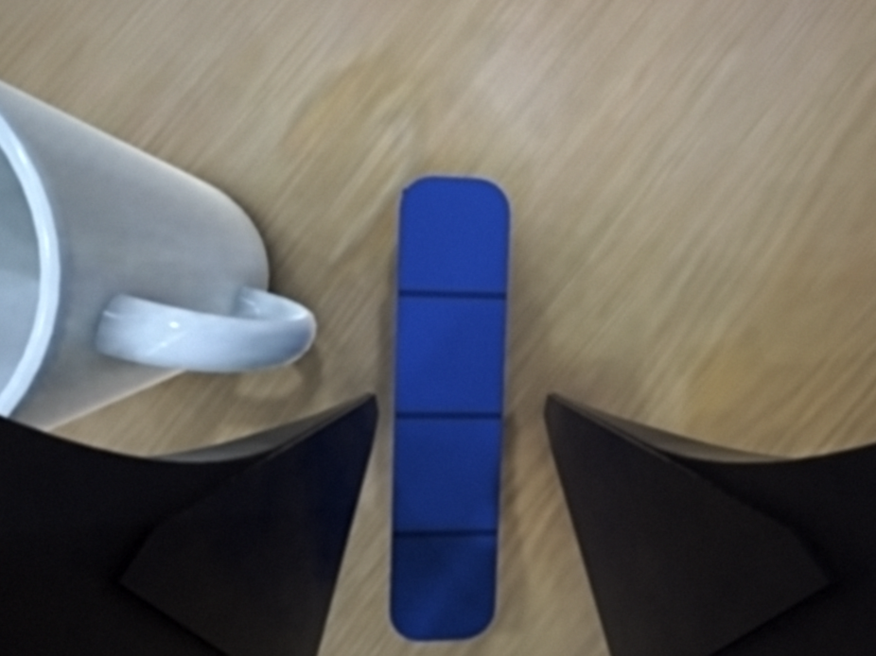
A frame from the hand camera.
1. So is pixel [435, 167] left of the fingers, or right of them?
It's left for pixel [435, 167].
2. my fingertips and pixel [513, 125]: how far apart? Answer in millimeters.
My estimate: 112 millimeters.
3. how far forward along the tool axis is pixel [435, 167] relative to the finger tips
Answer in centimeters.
7.1 centimeters or so.
